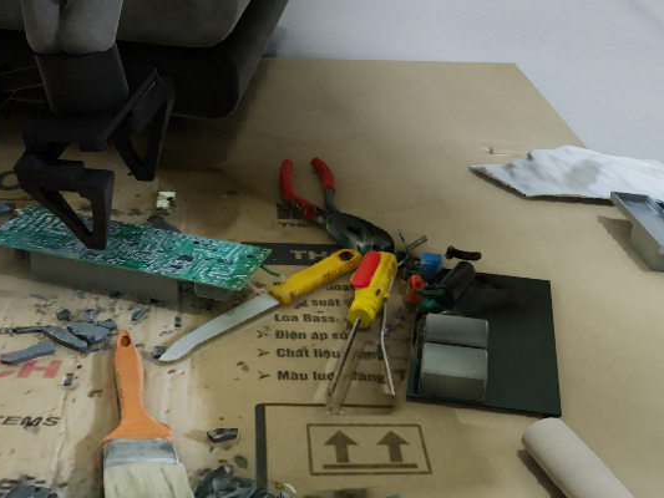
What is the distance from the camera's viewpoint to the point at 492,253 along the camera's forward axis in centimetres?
102.4

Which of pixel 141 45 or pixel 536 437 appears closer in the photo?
pixel 536 437

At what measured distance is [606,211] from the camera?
1.12 metres

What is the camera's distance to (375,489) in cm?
72.9

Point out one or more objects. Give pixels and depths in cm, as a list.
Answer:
- pliers [358, 235]: 102.5 cm
- yellow handled knife [277, 298]: 91.6 cm
- green circuit board [47, 249]: 91.6 cm
- crumpled white sheet [552, 176]: 113.3 cm
- orange paint brush [127, 463]: 71.6 cm

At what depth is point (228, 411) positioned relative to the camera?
0.79 metres

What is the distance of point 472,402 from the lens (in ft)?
2.66

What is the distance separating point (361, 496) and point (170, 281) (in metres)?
0.26

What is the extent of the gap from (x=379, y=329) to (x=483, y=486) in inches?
7.57

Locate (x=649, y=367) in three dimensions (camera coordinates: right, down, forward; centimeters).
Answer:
(23.9, 8.9, 87.5)

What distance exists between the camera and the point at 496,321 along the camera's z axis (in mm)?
910

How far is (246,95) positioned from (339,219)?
0.35m

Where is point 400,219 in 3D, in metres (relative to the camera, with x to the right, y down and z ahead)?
(0.063, -0.027, 1.071)

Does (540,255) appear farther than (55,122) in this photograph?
Yes

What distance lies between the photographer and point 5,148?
1.15 meters

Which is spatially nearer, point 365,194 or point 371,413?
point 371,413

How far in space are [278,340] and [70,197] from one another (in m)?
0.30

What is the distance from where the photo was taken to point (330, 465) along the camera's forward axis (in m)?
0.75
